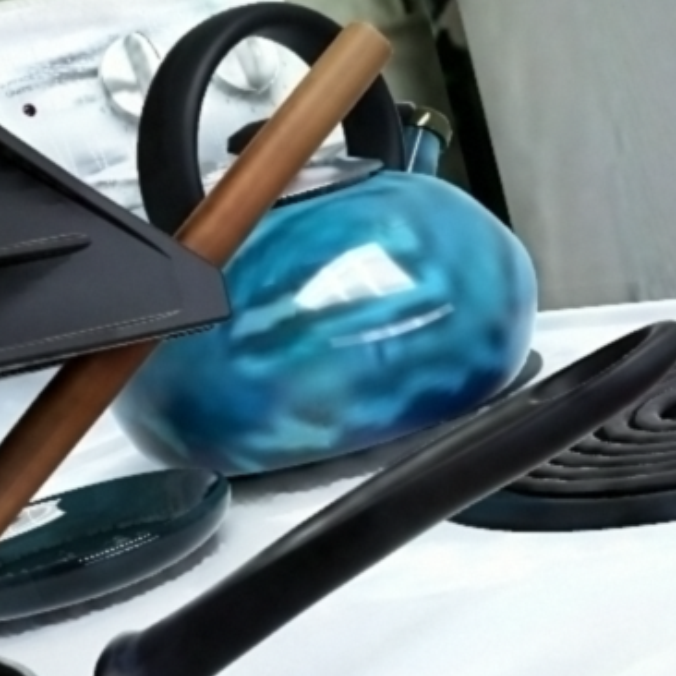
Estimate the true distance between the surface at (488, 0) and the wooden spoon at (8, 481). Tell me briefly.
Around 0.899 m, point to point.
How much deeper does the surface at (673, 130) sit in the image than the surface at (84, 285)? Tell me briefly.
The surface at (673, 130) sits 0.759 m further back.
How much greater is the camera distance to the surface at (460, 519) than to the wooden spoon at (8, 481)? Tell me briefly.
It's 0.244 m farther away.
